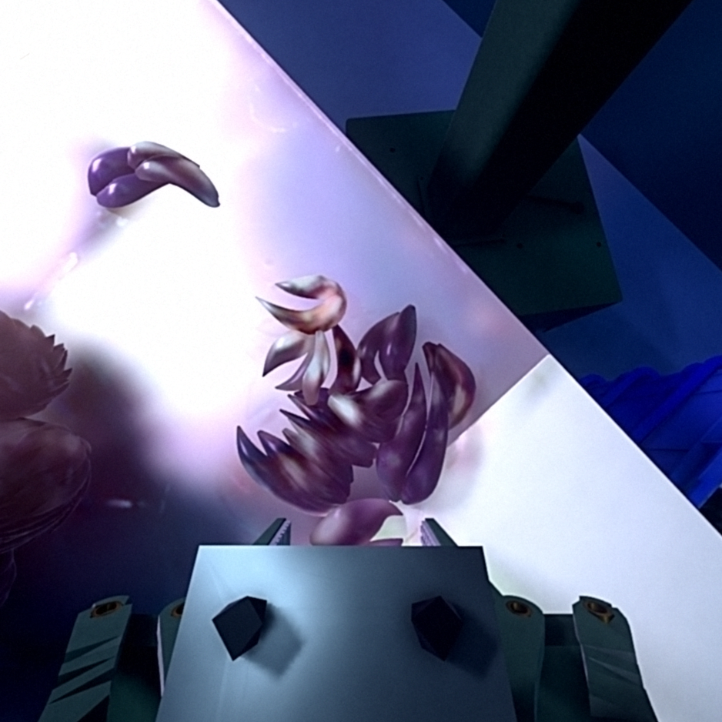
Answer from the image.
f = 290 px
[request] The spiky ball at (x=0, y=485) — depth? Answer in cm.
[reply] ~10.6 centimeters.
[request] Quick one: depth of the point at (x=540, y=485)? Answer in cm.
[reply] ~16.6 centimeters.
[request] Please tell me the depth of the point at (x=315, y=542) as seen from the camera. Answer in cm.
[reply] ~15.1 centimeters.
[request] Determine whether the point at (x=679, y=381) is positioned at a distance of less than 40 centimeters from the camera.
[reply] Nope.
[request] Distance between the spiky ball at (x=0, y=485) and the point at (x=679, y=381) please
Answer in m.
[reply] ~0.892 meters.
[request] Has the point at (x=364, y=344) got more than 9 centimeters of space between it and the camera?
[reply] Yep.
